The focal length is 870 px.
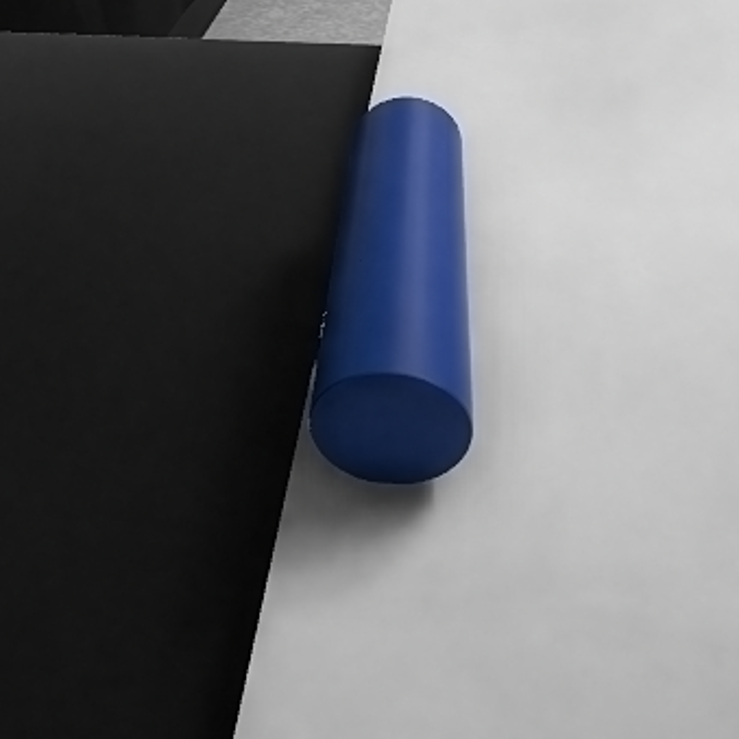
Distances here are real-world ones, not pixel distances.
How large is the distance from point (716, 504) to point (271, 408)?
46mm

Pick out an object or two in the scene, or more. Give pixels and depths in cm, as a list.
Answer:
- thin blue cylinder (389, 247): 8.6 cm

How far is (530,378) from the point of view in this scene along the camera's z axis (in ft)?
0.309

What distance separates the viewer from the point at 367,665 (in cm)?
7.3

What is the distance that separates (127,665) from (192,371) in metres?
0.035

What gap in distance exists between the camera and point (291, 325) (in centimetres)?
10.9

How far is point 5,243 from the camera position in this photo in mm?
122

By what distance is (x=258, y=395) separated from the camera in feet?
0.332

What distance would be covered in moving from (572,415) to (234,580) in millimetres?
36

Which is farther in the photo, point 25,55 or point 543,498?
point 25,55

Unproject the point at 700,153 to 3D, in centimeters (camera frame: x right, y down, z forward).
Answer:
(4.8, -3.2, 12.4)

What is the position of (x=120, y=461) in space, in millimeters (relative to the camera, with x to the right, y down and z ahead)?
(-27, 9, 95)

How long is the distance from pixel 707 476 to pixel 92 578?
5.8 centimetres

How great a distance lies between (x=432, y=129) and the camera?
4.08 inches

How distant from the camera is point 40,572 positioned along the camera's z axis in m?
0.086

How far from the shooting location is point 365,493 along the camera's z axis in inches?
3.31
